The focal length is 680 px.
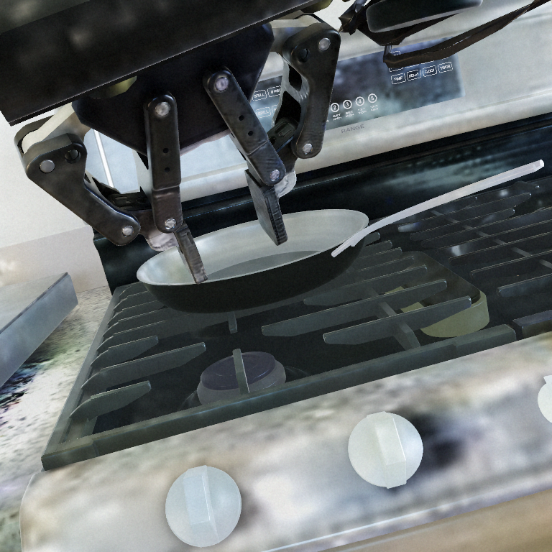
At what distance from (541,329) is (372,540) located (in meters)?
0.206

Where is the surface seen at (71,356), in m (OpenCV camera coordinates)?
(-0.236, 0.092, 0.789)

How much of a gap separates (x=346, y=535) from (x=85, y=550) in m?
0.170

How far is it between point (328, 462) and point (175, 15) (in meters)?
0.353

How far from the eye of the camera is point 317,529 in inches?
17.10

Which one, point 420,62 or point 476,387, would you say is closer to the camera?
point 420,62

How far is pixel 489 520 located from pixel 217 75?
346 millimetres

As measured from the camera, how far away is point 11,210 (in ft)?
3.511

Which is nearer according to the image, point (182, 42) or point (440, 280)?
point (182, 42)

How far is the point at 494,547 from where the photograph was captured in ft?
1.501

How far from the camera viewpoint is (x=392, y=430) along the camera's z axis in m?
0.430

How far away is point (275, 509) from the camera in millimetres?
442

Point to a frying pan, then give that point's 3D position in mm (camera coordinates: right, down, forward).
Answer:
(272, 269), at (-3, -6, 647)

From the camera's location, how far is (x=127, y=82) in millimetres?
181

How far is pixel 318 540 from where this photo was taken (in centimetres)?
43.2

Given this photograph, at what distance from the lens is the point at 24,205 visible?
3.513 ft

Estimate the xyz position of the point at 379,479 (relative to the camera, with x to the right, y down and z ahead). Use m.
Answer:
(0.067, 0.131, 0.442)

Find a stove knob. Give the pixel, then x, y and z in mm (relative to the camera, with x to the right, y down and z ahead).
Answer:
[195,509], at (-49, 143, 418)

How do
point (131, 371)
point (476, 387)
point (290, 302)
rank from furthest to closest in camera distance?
point (290, 302) → point (131, 371) → point (476, 387)
